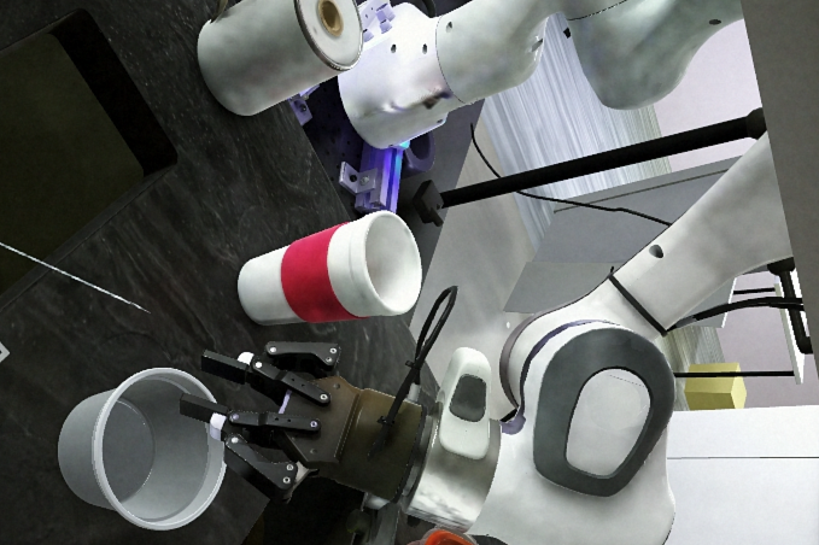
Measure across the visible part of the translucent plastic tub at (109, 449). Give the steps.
Physical size ≈ 11.3 cm
Endpoints: (114, 389), (182, 525)
Apparent size = √((182 − 114)² + (525 − 389)²) = 152 px
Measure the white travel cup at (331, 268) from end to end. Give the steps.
Physical size ≈ 17.5 cm
Endpoints: (237, 279), (420, 259)
Apparent size = √((420 − 237)² + (279 − 259)²) = 184 px
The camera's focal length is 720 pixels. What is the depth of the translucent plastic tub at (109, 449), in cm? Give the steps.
Distance from the camera = focal length × physical size / apparent size = 720 × 11.3 / 152 = 53.5 cm
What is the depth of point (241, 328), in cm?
69.3
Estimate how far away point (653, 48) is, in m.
0.733
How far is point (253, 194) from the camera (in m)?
0.721
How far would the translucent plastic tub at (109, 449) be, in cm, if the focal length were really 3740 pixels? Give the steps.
Distance from the camera = focal length × physical size / apparent size = 3740 × 11.3 / 152 = 278.0 cm
